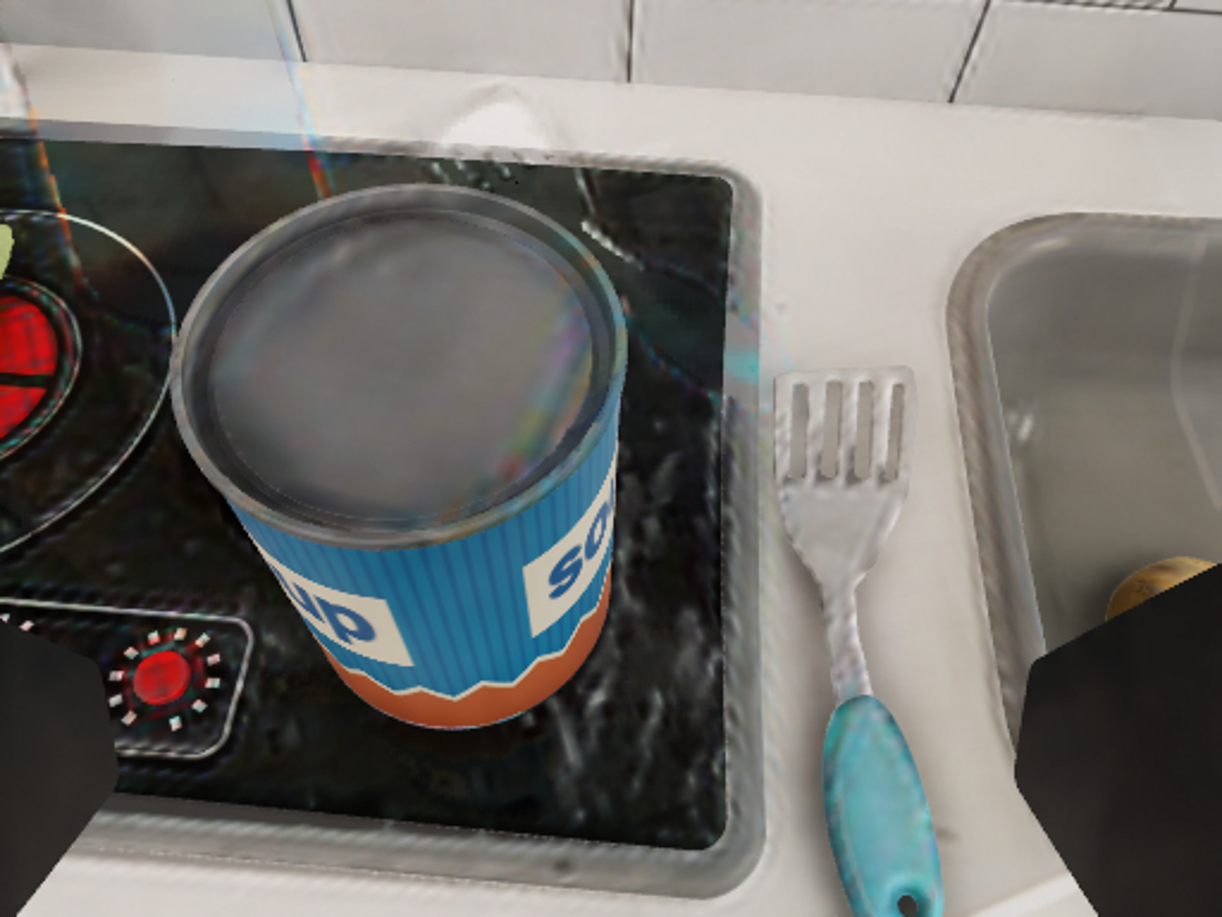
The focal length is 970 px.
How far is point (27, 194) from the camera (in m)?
0.267
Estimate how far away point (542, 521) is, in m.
0.135
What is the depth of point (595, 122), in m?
0.293
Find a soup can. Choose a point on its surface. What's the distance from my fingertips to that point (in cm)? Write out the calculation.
Where the fingertips would meet: pixel (565, 716), depth ≈ 8.1 cm
Soup can: pixel (478, 512), depth ≈ 12.9 cm
Forward = object depth - fingertip depth = 12.9 - 8.1 = 4.8 cm
Right of the fingertips ≈ -1.4 cm
Down from the fingertips ≈ -1.4 cm
Straight-line distance = √(forward² + right² + down²) = √(4.8² + (-1.4)² + (-1.4)²) = 5.2 cm
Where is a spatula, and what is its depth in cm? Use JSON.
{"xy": [886, 772], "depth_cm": 18.4}
